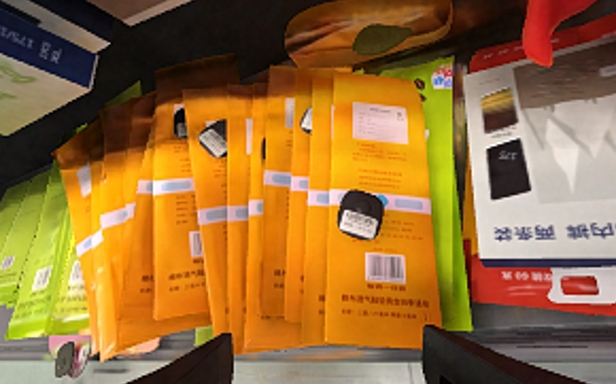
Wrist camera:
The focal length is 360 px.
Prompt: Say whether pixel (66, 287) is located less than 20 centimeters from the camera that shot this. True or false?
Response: false

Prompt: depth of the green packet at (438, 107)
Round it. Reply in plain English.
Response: The green packet at (438, 107) sits 39 centimeters from the camera.

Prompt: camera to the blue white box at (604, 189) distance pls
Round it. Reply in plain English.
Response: The distance between the lens and the blue white box at (604, 189) is 27 centimeters.

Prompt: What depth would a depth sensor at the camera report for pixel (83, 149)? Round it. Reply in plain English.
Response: Looking through the camera, pixel (83, 149) is about 49 centimeters away.

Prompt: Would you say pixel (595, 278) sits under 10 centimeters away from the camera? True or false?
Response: false

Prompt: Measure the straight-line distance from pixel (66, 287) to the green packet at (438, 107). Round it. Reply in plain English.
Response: Going straight from pixel (66, 287) to the green packet at (438, 107) covers 48 centimeters.

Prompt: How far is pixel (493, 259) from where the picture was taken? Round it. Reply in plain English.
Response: In camera coordinates, pixel (493, 259) has a depth of 29 centimeters.

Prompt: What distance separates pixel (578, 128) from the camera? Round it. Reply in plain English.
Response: From where the picture was taken, pixel (578, 128) is about 29 centimeters away.

